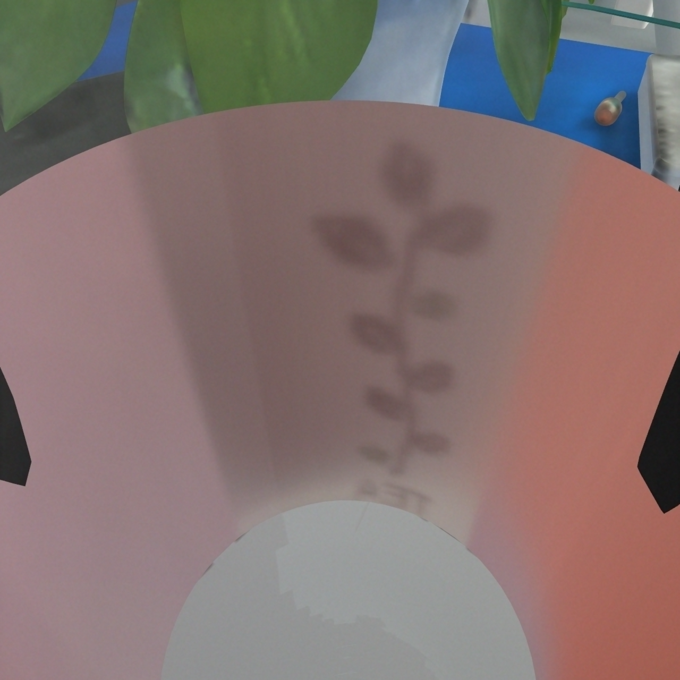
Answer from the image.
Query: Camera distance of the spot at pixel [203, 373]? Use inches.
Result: 3
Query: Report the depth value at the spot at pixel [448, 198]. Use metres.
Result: 0.07
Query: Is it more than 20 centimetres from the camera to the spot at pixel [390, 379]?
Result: No
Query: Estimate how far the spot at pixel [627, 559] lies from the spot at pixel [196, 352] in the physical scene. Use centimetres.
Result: 6
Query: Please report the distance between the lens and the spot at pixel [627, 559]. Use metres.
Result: 0.07
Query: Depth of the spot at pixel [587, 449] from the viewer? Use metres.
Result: 0.07
